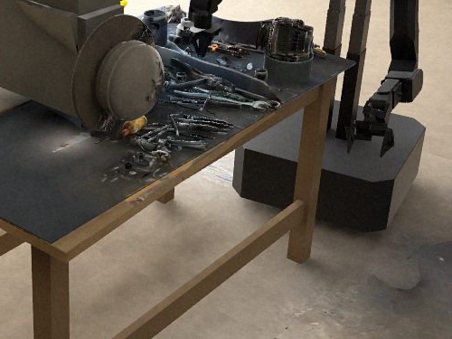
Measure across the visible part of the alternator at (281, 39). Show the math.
Real span ≈ 16.9 cm
Opposite edges: (256, 39), (312, 39)
Span in the image = 312 - 256 = 56 px
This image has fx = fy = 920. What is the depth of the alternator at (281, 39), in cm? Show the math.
Distance = focal length * real span / span in the image = 920 * 16.9 / 56 = 277.6 cm
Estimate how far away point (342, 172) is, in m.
3.25
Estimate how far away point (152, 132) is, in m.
2.35
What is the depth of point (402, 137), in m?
3.51
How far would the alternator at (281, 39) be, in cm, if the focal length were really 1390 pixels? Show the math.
Distance = focal length * real span / span in the image = 1390 * 16.9 / 56 = 419.5 cm
